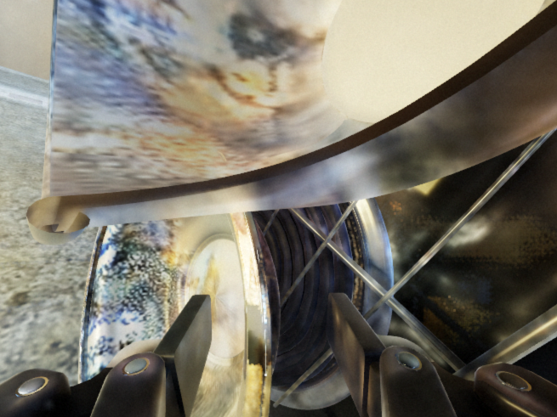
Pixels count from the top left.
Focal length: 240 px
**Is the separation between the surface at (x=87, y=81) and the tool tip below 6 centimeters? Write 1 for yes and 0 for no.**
0

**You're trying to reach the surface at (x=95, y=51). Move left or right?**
Left.

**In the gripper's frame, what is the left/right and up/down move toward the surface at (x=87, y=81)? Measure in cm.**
Left by 7.6 centimeters, then up by 9.7 centimeters.

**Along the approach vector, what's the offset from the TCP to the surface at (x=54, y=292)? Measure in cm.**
Approx. 19.5 centimeters.

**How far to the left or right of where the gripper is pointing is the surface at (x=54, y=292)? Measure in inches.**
Left by 10.7 inches.

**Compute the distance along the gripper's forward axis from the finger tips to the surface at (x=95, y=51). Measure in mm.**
Approx. 15 millimeters.

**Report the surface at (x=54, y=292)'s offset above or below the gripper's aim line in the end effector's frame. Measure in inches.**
Down by 3.1 inches.

